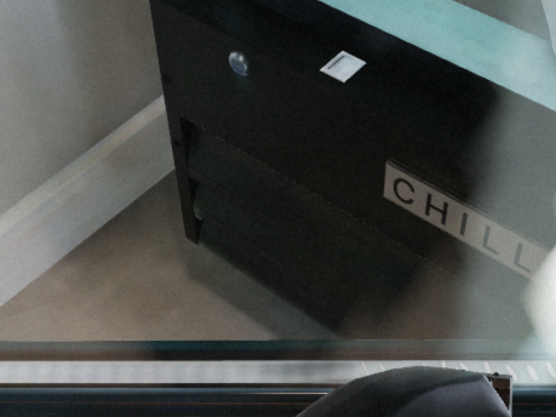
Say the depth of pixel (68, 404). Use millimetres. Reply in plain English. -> The camera is 553 mm from pixel (68, 404).
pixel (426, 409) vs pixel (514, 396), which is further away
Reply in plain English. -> It would be pixel (514, 396).
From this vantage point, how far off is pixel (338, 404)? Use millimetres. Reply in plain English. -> It's 265 mm away.
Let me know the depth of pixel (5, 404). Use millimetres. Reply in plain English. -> It's 554 mm away.
